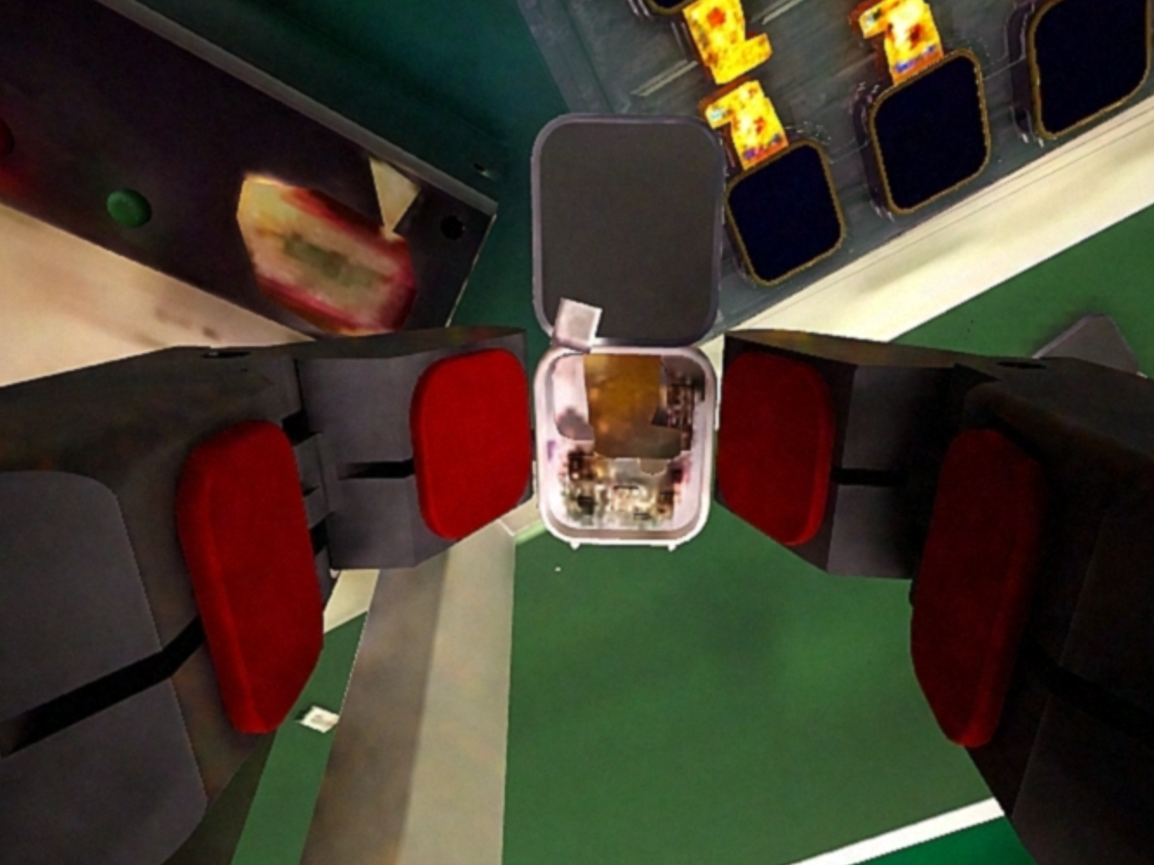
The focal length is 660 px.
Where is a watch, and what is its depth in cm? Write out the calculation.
Location: (655, 249)
Edge pixels: (628, 113), (628, 544)
Size in the image = 544 - 113 = 431 px
Actual size ~ 8.4 cm
Distance = focal length * actual size / size in the image = 660 * 8.4 / 431 = 12.9 cm
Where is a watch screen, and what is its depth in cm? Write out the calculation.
Location: (1102, 7)
Edge pixels: (1039, 8), (1150, 8)
Size in the image = 1150 - 1039 = 111 px
Actual size ~ 3.4 cm
Distance = focal length * actual size / size in the image = 660 * 3.4 / 111 = 20.2 cm
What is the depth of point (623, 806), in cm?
49.1
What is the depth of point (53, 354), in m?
0.159
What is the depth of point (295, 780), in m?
0.427
